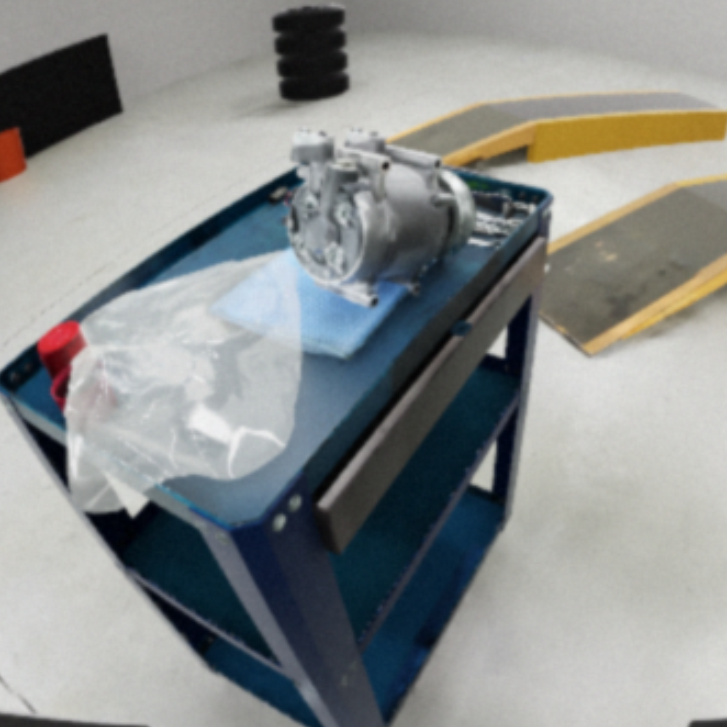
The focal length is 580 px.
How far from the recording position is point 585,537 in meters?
1.22

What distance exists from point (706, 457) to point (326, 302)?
1250mm

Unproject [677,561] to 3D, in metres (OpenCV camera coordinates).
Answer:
(0.713, 0.437, 1.135)

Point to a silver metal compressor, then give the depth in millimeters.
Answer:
[363,205], 501 millimeters

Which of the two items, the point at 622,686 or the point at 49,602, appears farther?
the point at 49,602

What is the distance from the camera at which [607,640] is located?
1.02m

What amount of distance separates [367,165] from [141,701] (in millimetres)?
1102

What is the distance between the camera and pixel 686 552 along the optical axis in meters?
1.15

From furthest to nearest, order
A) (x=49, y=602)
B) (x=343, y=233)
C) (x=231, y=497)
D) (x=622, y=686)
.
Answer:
1. (x=49, y=602)
2. (x=622, y=686)
3. (x=343, y=233)
4. (x=231, y=497)

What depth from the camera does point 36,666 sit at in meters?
1.08

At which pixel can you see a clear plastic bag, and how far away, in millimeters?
(231, 405), 482 millimeters

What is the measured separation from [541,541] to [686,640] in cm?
40.0

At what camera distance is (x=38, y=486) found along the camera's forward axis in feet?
4.99

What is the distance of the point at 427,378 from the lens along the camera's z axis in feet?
1.72

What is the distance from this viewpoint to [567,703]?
36.38 inches

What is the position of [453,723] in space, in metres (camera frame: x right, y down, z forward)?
(0.153, 0.665, 0.927)

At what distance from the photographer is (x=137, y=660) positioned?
108.7cm

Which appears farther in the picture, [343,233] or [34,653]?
[34,653]

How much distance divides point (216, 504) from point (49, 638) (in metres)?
1.08
